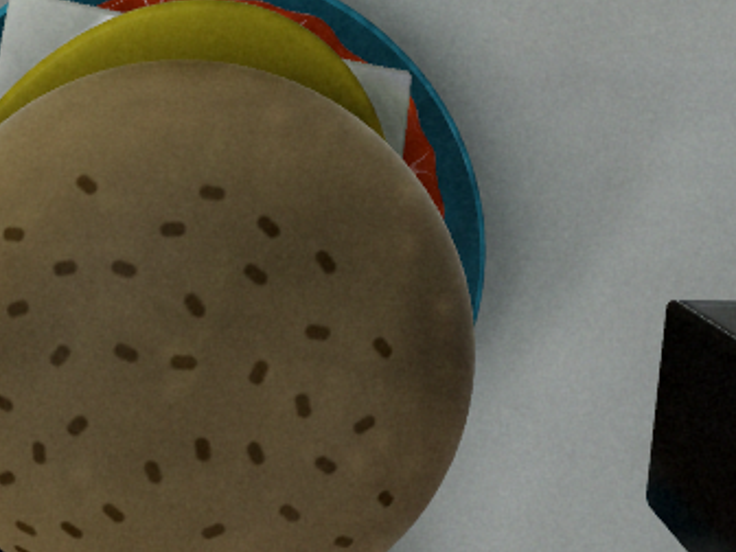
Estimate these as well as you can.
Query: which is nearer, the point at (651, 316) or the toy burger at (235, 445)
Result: the toy burger at (235, 445)
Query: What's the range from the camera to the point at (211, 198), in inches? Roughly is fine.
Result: 4 inches, roughly.
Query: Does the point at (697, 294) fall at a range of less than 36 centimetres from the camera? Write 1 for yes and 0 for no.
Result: 1
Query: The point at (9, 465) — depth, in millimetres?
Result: Estimated at 97 millimetres.
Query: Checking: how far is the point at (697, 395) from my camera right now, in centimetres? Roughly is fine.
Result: 9 centimetres, roughly.
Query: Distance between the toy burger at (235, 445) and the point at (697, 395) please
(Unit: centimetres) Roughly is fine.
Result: Around 4 centimetres, point to point.
